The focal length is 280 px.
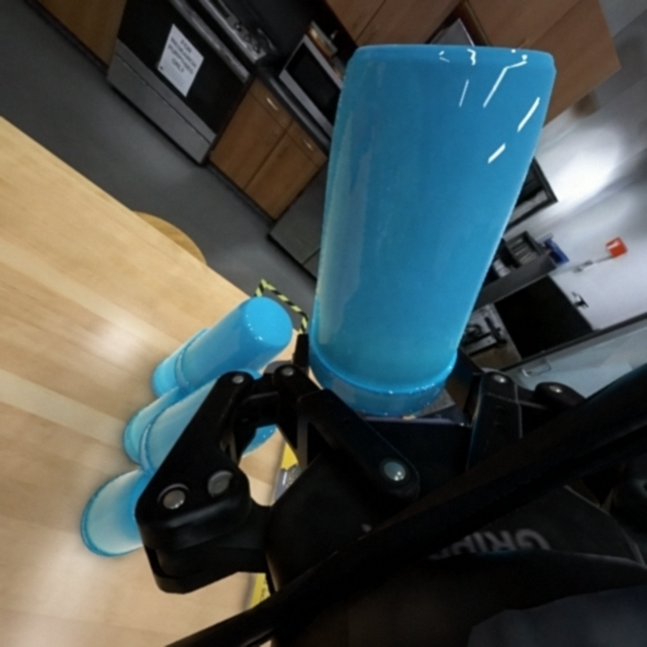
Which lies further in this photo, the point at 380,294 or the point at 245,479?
the point at 380,294

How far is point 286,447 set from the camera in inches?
17.92

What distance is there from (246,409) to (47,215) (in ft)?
1.585

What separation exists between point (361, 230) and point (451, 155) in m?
0.028

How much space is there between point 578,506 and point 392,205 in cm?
8.6

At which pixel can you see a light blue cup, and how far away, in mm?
(445, 126), 62 mm

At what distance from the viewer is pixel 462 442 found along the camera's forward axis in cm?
8.5

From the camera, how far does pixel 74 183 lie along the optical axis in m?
0.439

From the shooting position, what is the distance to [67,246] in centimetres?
38.7

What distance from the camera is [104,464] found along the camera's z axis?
30.6 centimetres

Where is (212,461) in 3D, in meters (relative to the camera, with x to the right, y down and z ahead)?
(-0.028, 0.035, 0.072)

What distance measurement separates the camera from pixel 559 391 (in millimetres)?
108

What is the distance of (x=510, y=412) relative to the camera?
8.8 cm

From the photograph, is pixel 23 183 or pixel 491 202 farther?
pixel 23 183

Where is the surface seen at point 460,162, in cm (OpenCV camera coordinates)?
(3.2, -3.7, 6.5)

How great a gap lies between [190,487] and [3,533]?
1.081ft

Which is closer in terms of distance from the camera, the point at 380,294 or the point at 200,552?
the point at 200,552

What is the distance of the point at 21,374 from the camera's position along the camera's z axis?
29.6 centimetres
